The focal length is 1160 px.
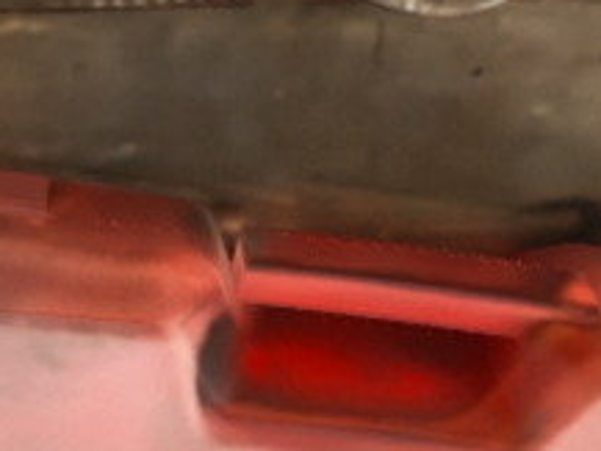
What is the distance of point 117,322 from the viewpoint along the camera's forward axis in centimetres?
40.6

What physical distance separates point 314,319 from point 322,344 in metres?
0.02

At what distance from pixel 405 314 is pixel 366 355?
2.5 centimetres

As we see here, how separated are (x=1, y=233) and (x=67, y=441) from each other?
0.08m

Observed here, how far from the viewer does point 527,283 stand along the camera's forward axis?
469 mm

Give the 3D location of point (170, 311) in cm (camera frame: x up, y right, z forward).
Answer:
(-3.1, -4.6, 41.5)

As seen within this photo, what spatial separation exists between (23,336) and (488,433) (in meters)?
0.18

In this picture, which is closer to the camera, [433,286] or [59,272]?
[59,272]

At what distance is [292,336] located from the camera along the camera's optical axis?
1.536ft

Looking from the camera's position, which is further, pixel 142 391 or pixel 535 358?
pixel 535 358

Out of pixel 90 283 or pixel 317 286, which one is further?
pixel 317 286

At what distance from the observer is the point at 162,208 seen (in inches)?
18.13

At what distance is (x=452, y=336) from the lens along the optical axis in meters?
0.50

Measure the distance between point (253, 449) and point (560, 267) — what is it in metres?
0.15

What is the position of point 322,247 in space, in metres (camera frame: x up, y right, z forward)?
(-0.009, 0.008, 0.455)

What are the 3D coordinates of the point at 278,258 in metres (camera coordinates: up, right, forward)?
(-0.013, -0.009, 0.442)

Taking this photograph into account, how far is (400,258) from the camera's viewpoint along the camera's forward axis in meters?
0.46

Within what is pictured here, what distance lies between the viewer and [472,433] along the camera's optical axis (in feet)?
1.52

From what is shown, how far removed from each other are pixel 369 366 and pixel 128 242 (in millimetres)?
108

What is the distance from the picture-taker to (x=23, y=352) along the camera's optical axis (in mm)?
409

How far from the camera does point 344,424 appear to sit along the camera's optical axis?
1.479ft
